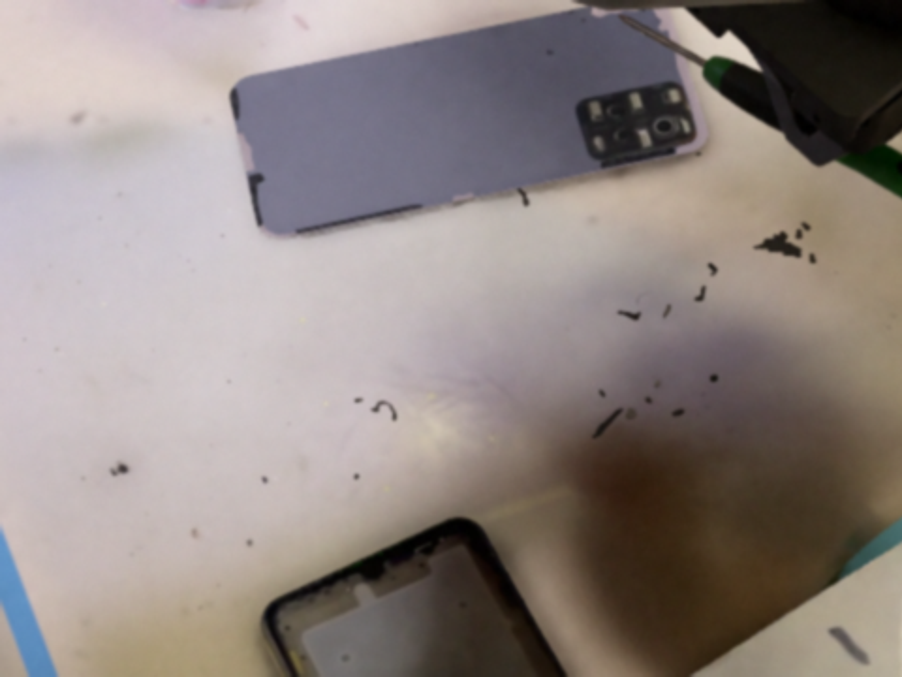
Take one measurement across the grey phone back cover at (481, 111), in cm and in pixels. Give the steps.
Real size ≈ 16.0 cm
Opposite edges: (242, 161), (688, 69)
Size in the image = √((688 - 242)² + (161 - 69)²) = 455 px
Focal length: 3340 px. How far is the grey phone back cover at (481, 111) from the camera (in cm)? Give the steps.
Depth = focal length · real size / size in the image = 3340 · 16.0 / 455 = 117.5 cm
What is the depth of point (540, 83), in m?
1.178
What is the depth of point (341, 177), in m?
1.159
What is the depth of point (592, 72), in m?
1.180
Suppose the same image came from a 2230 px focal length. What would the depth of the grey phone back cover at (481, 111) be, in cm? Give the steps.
Depth = focal length · real size / size in the image = 2230 · 16.0 / 455 = 78.4 cm
